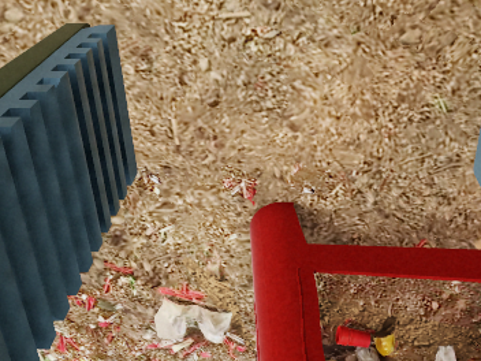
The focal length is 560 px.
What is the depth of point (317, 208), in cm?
48.8
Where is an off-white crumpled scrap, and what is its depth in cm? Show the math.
Pixel: (185, 317)
Opposite edges: (155, 315), (226, 332)
Size in the image = sqrt((226 - 155)^2 + (332 - 315)^2) = 73 px
Actual size ≈ 7.1 cm
Distance = focal length * actual size / size in the image = 560 * 7.1 / 73 = 54.5 cm
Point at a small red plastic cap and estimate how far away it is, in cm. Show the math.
Pixel: (360, 339)
Opposite edges: (336, 334), (370, 341)
Size in the image = sqrt((370 - 336)^2 + (341 - 334)^2) = 35 px
Actual size ≈ 3.4 cm
Distance = focal length * actual size / size in the image = 560 * 3.4 / 35 = 54.4 cm
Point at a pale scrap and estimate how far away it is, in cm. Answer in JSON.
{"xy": [447, 354], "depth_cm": 56.4}
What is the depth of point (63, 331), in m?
0.570
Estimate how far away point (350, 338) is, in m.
0.542
